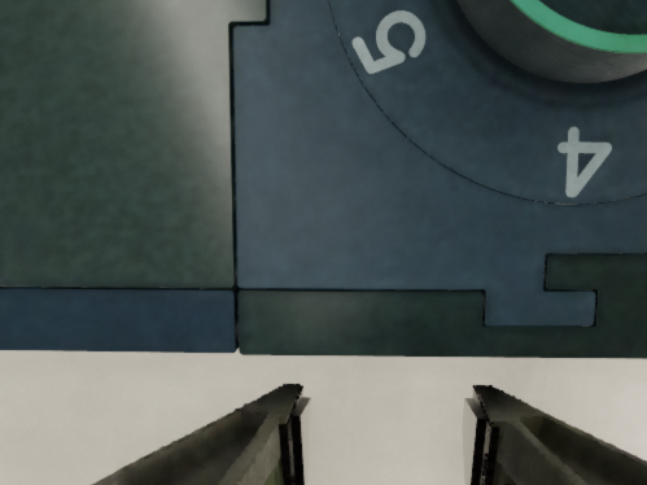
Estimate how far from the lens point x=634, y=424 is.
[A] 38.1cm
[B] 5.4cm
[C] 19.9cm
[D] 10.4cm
[C]
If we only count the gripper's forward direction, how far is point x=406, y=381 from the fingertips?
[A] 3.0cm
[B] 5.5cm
[B]
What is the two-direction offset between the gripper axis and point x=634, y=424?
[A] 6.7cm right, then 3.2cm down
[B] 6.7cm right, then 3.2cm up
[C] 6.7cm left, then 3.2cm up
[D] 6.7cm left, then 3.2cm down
[A]
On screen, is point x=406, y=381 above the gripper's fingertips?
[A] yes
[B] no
[A]
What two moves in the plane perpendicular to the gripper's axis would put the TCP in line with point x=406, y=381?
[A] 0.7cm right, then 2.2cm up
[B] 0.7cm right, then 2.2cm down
[B]
